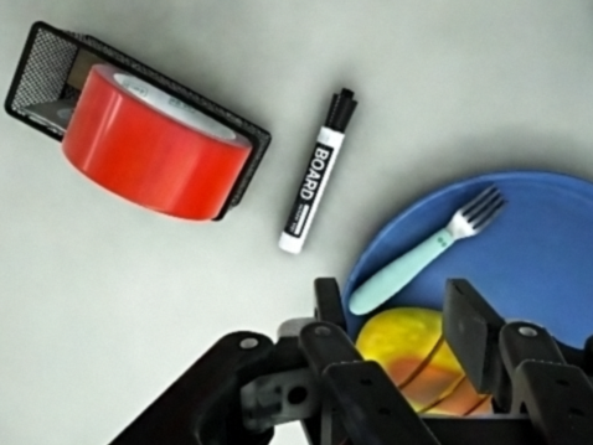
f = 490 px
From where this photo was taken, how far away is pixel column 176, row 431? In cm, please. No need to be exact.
It's roughly 9 cm from the lens.
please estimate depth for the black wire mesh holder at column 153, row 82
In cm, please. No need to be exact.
Looks like 29 cm.
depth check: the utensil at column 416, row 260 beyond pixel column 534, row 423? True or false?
True
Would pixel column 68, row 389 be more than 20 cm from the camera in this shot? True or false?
True
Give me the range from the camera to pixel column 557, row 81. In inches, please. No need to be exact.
Around 13 in.
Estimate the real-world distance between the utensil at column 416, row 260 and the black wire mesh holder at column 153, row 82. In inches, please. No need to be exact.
It's about 8 in.
